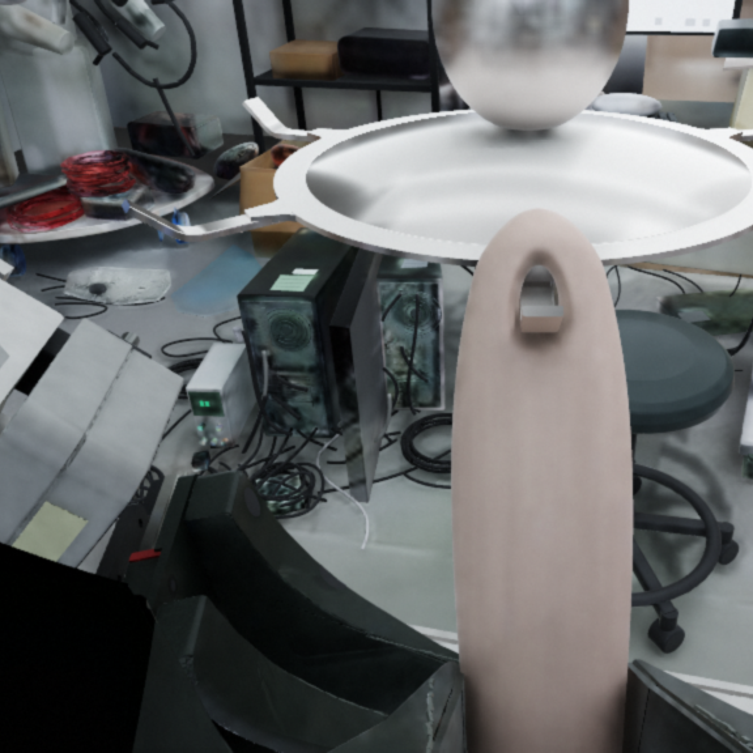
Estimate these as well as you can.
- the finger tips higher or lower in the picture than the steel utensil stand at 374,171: lower
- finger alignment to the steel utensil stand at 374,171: 1 inch to the left, then 2 inches up
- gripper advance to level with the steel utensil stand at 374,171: 2 inches
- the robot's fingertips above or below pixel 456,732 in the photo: above
